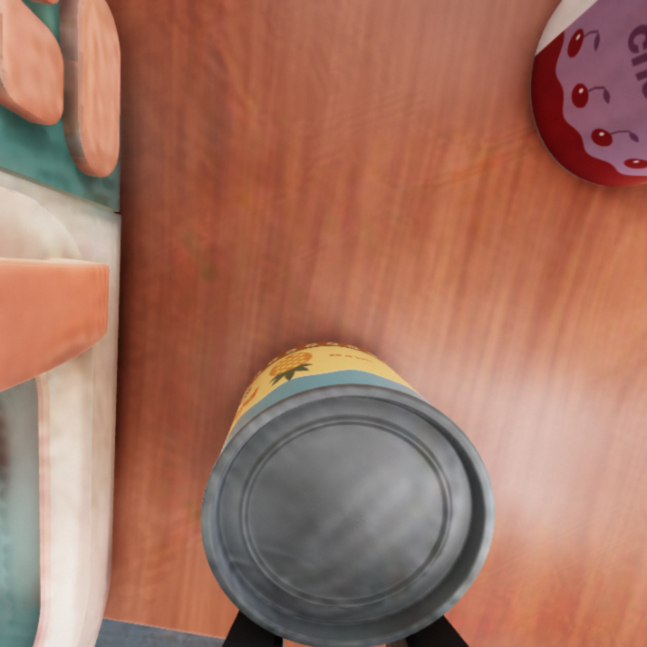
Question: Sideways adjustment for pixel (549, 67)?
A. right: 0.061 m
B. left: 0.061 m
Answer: A

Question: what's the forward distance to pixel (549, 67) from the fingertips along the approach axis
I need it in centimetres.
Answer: 1.2 cm

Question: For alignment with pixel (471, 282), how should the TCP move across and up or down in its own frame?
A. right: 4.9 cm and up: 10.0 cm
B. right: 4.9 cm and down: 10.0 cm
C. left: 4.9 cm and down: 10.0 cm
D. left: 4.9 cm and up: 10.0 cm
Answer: A

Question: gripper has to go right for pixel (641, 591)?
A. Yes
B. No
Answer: A

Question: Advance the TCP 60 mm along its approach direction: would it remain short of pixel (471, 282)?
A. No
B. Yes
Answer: A

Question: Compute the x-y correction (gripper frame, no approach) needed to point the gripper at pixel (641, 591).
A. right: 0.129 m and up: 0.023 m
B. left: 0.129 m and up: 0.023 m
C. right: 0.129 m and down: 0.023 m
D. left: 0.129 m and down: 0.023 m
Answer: C

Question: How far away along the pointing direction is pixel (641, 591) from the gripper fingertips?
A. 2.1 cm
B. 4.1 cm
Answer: B

